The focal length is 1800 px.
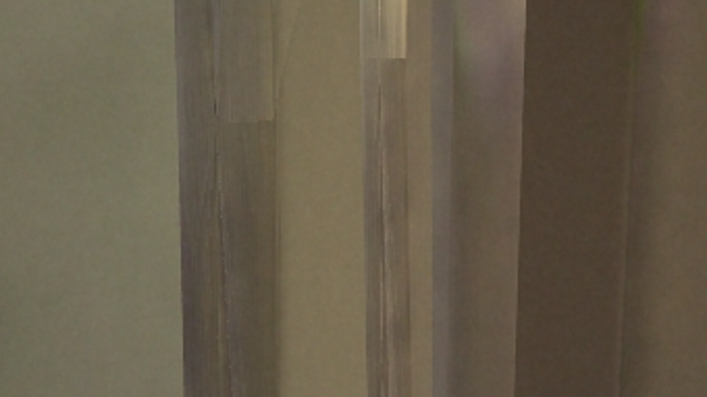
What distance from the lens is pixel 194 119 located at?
0.280 ft

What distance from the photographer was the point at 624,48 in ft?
0.365

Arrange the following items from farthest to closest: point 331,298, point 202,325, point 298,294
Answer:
point 331,298
point 298,294
point 202,325

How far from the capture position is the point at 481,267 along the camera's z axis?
0.333 ft

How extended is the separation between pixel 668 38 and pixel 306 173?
2.5 cm

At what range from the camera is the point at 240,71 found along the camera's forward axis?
0.278ft

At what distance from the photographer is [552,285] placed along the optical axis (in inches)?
6.54

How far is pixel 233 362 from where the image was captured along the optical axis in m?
0.087

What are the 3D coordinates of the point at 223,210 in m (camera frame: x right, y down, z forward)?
(-0.006, 0.001, 0.086)

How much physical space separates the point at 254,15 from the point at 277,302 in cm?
1.4

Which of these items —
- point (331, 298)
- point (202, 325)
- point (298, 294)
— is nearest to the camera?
point (202, 325)

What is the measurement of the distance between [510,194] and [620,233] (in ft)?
0.047

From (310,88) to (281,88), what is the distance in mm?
24

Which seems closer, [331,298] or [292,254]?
[292,254]

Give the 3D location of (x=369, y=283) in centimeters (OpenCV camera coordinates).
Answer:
(0.1, 0.4, 9.0)

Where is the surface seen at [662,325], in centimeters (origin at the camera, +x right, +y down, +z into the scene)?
(1.9, 0.8, 10.8)

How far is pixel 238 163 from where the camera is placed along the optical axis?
0.281 ft

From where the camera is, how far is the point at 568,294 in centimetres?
14.8

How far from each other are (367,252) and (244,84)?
0.011 m

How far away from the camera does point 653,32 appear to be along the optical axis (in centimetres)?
10.4
